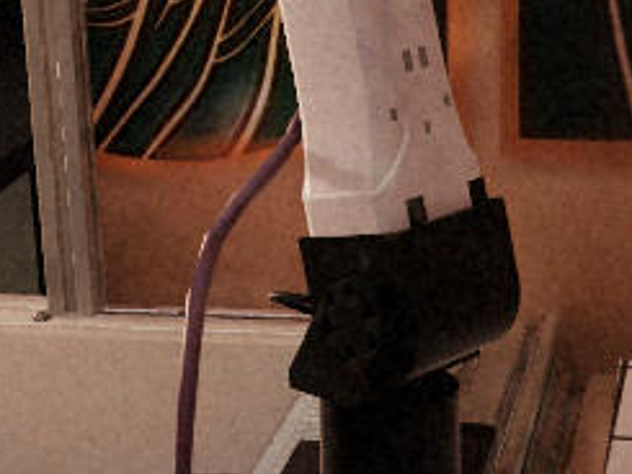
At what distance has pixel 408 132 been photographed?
2.589 ft

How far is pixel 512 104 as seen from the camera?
113.2cm

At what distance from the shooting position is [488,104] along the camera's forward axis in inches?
44.70

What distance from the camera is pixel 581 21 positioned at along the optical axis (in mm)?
1109

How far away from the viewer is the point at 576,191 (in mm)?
1140

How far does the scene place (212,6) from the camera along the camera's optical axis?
115.4 centimetres

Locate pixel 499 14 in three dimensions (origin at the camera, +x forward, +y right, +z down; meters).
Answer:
(1.118, 0.106, -0.130)

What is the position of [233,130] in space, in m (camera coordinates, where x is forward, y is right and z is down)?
(1.174, -0.050, -0.065)

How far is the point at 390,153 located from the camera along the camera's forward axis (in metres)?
0.79

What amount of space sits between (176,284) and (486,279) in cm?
43.0

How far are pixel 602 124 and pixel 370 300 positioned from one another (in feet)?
1.24

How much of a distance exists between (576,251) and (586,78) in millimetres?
106

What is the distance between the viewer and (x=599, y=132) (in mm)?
1126

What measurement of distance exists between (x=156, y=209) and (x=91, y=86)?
0.09m

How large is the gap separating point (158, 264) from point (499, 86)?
0.800ft

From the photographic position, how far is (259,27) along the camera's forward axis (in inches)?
45.33

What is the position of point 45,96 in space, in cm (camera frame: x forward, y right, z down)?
(116.6, -16.1, -8.4)
